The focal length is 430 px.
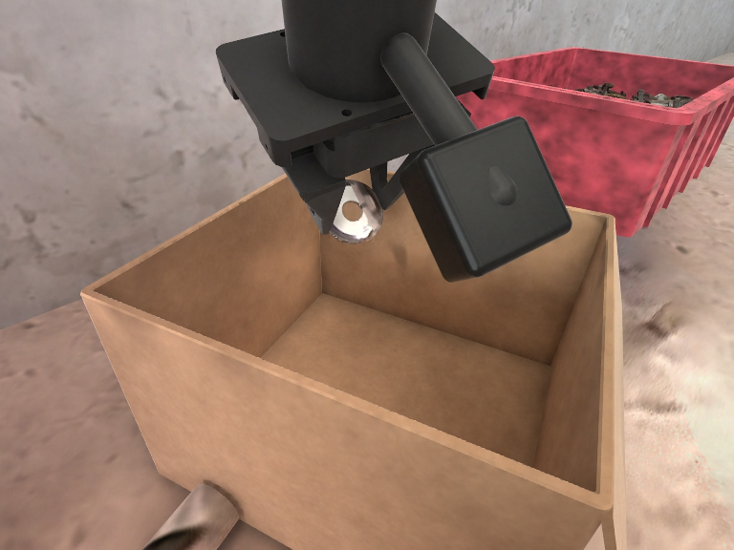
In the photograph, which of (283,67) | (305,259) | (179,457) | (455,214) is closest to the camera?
(455,214)

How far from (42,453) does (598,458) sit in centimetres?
31.5

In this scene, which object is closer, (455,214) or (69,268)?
(455,214)

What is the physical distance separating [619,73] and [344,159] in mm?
866

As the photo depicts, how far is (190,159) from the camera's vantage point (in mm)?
419

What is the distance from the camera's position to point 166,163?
404mm

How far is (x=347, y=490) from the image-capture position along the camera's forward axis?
0.561 feet

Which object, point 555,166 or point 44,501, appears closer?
point 44,501

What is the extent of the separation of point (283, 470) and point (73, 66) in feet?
1.09

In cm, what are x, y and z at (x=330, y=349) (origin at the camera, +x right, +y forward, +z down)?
(-2.9, 34.3, 5.9)

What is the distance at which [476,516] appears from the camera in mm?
142

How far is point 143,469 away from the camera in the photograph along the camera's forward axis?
26.6 centimetres

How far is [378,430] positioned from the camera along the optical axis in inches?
5.56

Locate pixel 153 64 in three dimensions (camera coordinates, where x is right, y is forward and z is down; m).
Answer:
(-0.179, 0.362, -0.176)

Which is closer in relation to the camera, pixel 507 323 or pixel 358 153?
pixel 358 153

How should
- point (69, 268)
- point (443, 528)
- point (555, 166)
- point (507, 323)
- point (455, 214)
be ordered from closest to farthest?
point (455, 214) → point (443, 528) → point (507, 323) → point (69, 268) → point (555, 166)

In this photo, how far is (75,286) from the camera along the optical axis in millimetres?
393

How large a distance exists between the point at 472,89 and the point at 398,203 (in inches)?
5.56

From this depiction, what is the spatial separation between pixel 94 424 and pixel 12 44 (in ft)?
0.87

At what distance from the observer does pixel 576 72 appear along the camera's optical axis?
2.828 feet

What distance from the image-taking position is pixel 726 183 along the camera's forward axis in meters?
0.68

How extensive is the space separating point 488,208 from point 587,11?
3.236 feet

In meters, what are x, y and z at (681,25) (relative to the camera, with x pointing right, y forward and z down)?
(0.985, 1.354, -0.782)
